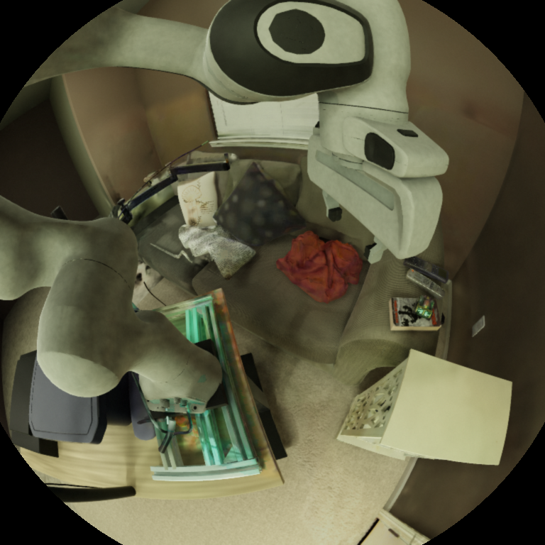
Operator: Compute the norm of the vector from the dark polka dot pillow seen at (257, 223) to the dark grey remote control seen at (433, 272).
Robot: I get 95.1 cm.
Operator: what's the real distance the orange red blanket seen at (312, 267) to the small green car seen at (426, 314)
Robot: Around 57.0 cm.
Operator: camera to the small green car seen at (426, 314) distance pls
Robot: 51.1 cm, roughly.
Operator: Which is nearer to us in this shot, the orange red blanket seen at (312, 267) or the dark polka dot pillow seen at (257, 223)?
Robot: The orange red blanket is nearer.
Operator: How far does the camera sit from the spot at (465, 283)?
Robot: Approximately 105.5 cm.
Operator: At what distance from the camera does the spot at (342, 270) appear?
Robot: That's 101.1 cm.
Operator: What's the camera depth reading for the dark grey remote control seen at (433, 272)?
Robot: Roughly 63.7 cm.
